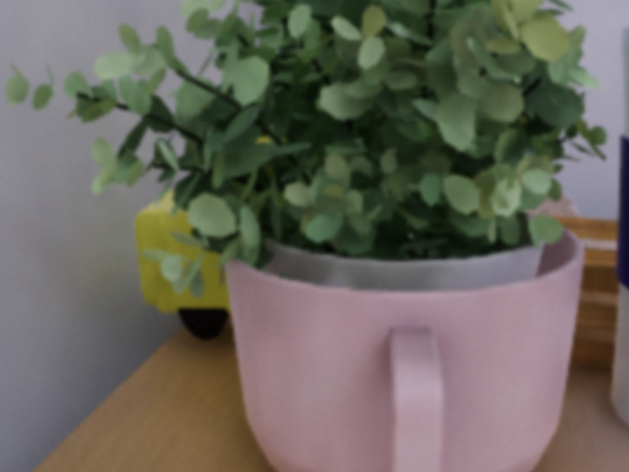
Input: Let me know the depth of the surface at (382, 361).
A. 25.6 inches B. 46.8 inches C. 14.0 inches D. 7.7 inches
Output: D.
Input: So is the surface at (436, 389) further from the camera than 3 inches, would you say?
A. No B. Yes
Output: B.
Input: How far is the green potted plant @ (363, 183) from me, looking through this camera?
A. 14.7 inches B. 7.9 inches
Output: B.
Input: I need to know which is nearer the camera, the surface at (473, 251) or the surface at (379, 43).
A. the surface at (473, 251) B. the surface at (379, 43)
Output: B.
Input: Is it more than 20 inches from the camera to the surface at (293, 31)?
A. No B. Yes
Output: A.
